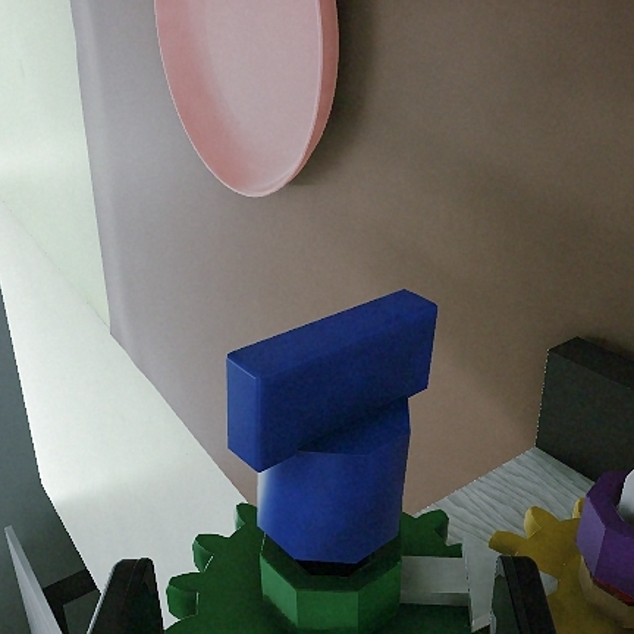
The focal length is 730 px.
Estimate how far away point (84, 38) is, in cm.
70.6
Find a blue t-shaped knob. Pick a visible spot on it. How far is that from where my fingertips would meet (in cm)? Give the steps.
Where the fingertips would meet: at (326, 572), depth ≈ 13.6 cm
Blue t-shaped knob: at (298, 398), depth ≈ 14.3 cm
Forward = object depth - fingertip depth = 14.3 - 13.6 = 0.7 cm
Right of the fingertips ≈ -0.6 cm
Down from the fingertips ≈ -3.2 cm
Total distance = sqrt(forward^2 + right^2 + down^2) = sqrt(0.7^2 + (-0.6)^2 + (-3.2)^2) = 3.3 cm
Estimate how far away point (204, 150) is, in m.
0.51
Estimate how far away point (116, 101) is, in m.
0.68
